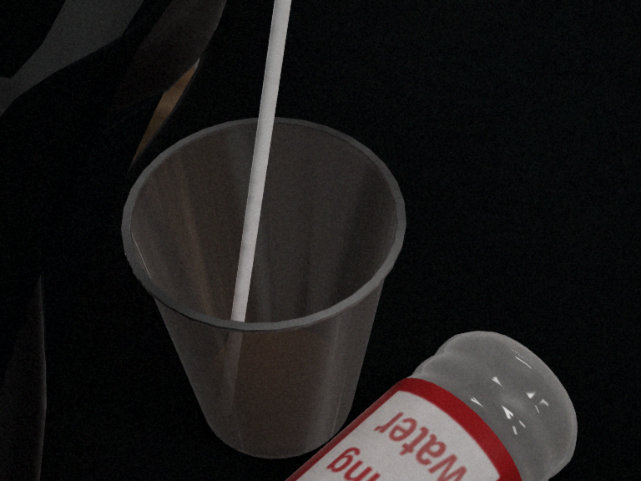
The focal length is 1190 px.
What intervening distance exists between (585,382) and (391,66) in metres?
0.204

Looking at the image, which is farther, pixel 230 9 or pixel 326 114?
pixel 230 9

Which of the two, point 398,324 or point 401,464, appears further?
point 398,324

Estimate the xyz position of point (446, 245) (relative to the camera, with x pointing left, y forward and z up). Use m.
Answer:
(-0.056, 0.526, -0.002)

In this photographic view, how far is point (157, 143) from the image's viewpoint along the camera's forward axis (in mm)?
572

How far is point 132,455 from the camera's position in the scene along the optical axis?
45.8 cm

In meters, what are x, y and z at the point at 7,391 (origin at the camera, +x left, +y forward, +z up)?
(0.111, 0.420, -0.053)

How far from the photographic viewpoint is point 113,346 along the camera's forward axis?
0.492 m

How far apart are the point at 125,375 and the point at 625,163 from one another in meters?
0.251

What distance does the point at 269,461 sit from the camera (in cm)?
45.6

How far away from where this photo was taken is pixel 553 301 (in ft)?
1.657

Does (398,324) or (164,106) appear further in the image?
(164,106)

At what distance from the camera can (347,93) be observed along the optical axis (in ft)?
1.937

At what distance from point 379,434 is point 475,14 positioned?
305 mm

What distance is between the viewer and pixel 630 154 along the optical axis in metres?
0.561

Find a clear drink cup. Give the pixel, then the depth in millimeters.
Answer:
(308,254), 461 millimeters

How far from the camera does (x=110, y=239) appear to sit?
53.0 cm

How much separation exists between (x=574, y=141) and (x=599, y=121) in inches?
0.76
